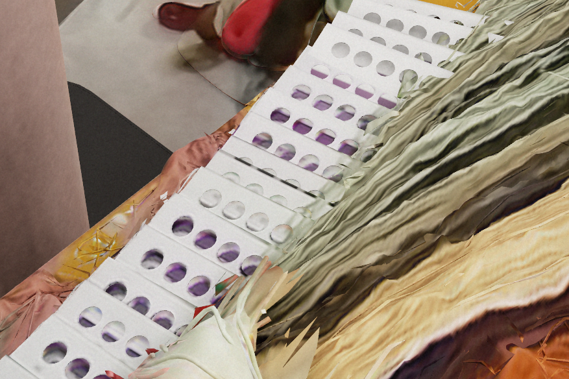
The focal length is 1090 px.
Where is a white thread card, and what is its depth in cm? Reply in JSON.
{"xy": [292, 169], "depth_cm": 52.5}
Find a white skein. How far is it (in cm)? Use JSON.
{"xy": [200, 348], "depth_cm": 41.4}
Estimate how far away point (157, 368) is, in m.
0.416
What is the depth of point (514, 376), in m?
0.429
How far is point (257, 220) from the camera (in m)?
0.508
